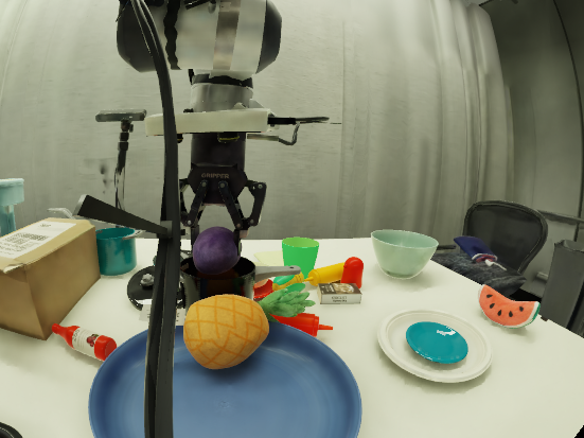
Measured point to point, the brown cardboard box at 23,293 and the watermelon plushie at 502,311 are 0.710 m apart.
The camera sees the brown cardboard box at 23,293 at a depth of 0.187 m.
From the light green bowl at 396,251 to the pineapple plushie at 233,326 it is 0.386 m.
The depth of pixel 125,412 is 0.156 m.
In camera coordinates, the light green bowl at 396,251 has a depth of 0.505 m.
